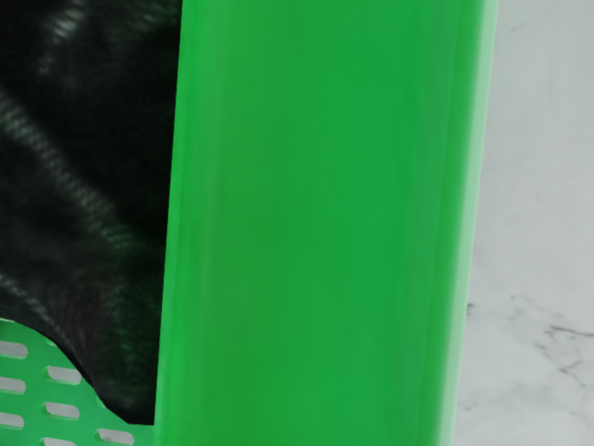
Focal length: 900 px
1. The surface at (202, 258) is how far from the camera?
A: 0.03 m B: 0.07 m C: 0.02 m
B
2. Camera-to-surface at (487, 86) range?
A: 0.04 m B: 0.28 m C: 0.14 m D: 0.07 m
D
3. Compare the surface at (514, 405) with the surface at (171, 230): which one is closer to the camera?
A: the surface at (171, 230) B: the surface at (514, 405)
A
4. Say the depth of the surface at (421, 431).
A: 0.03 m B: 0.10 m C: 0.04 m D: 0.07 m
D
